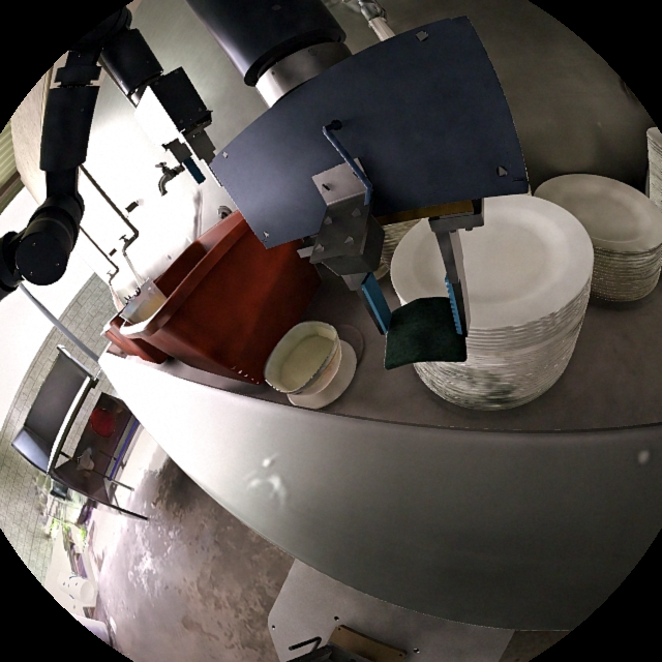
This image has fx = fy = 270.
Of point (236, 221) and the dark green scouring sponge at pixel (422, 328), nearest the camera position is the dark green scouring sponge at pixel (422, 328).
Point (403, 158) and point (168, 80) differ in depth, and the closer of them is point (403, 158).
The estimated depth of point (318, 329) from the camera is 47.0cm.
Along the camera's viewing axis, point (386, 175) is 9.9cm out.
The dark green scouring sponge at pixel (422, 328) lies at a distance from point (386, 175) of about 11.1cm.
